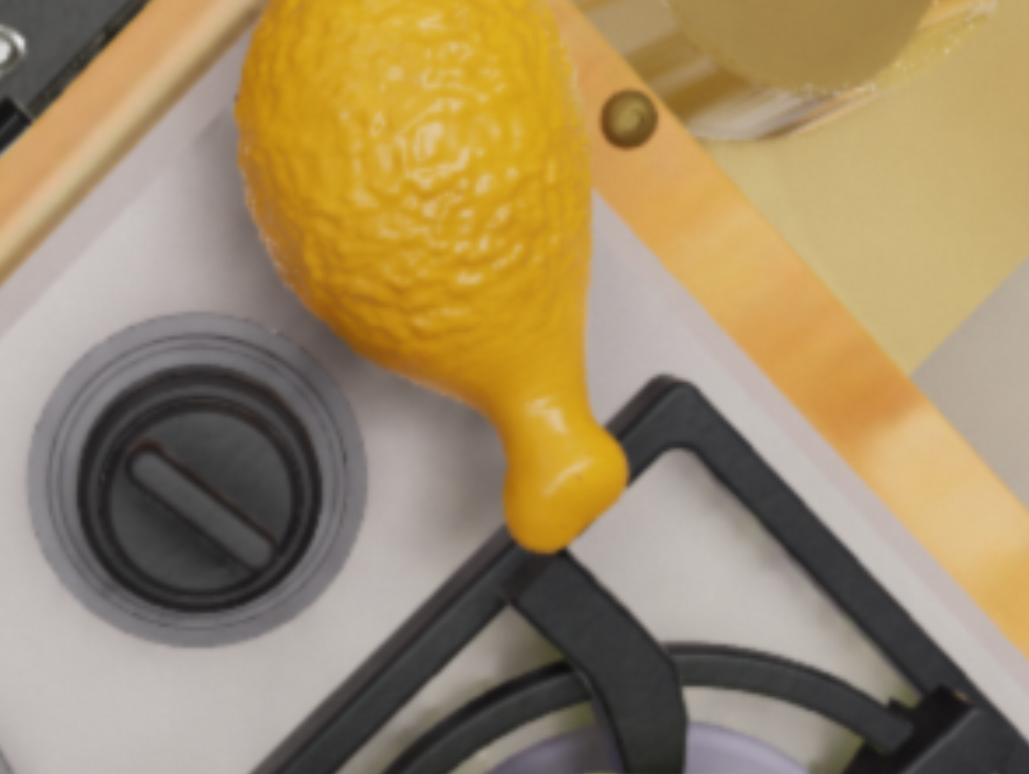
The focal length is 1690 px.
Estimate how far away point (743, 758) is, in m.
0.278
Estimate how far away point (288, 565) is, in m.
0.256
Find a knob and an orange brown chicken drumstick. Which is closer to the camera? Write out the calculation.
Knob: pixel (218, 436), depth: about 24.6 cm
Orange brown chicken drumstick: pixel (477, 278), depth: about 21.9 cm
Comparison: 21.9 < 24.6
Closer to the camera: orange brown chicken drumstick
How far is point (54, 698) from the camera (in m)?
0.270
